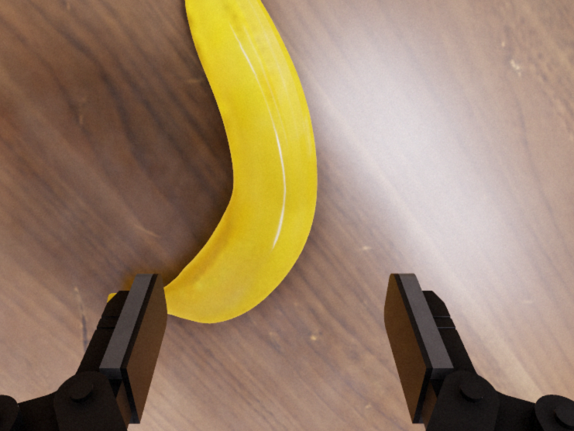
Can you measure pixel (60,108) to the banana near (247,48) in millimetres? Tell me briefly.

Roughly 95 mm.

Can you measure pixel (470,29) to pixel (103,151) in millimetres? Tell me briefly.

Roughly 171 mm.

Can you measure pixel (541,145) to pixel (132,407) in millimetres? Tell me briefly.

Roughly 200 mm.

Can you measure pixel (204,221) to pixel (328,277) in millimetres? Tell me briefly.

Roughly 67 mm.

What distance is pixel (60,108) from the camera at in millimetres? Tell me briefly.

About 200 mm.

